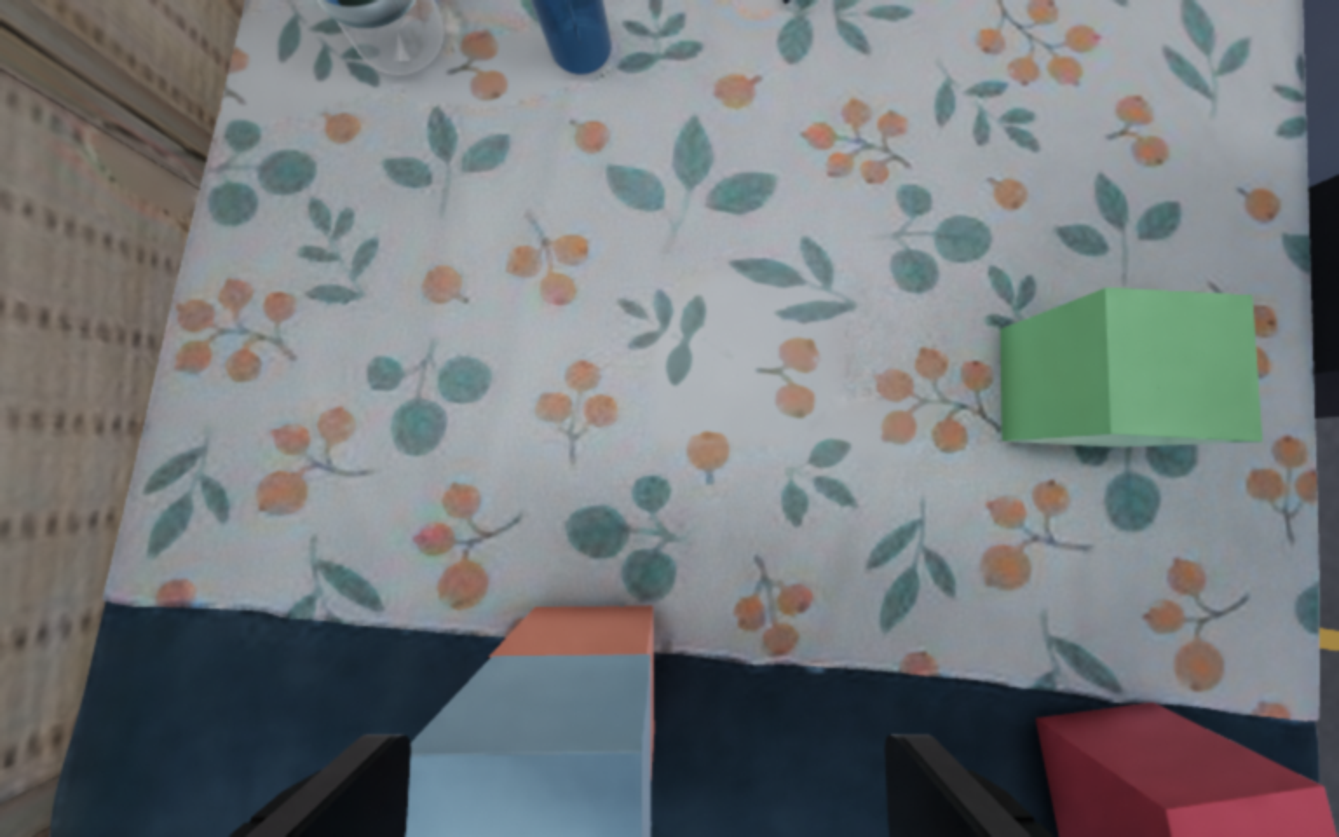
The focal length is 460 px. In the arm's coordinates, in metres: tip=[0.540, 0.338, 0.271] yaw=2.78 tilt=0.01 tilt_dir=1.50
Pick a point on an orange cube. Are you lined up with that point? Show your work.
Orange cube: pixel (591, 628)
Spot straight below the gripper: (661, 562)
Gap right in the image ≈ -0.034 m
Gap up in the image ≈ -0.026 m
Image right, in the arm's axes = (cos(yaw), sin(yaw)) = (cos(2.78), sin(2.78)) = (-0.935, 0.354)
Image up, in the arm's axes = (-sin(yaw), cos(yaw)) = (-0.354, -0.935)
Move = gap right × image right + gap up × image up = -0.034 × (-0.935, 0.354) + (-0.026) × (-0.354, -0.935) = (0.041, 0.012) m
New position = tip + move = (0.540, 0.338) + (0.041, 0.012) = (0.581, 0.350) m
Distance to move = √(0.041² + 0.012²) = 0.043 m
Lined up (within 0.02 m)? 0.043 ≥ 0.02, so no
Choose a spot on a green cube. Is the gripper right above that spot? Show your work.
Green cube: pixel (1081, 360)
Spot straight below the gripper: (661, 562)
Gap right in the image ≈ 0.210 m
Gap up in the image ≈ 0.109 m
Image right, in the arm's axes = (cos(yaw), sin(yaw)) = (cos(2.78), sin(2.78)) = (-0.935, 0.354)
Image up, in the arm's axes = (-sin(yaw), cos(yaw)) = (-0.354, -0.935)
Move = gap right × image right + gap up × image up = 0.210 × (-0.935, 0.354) + 0.109 × (-0.354, -0.935) = (-0.235, -0.028) m
New position = tip + move = (0.540, 0.338) + (-0.235, -0.028) = (0.305, 0.310) m
Distance to move = √((-0.235)² + (-0.028)²) = 0.237 m
Lined up (within 0.02 m)? 0.237 ≥ 0.02, so no
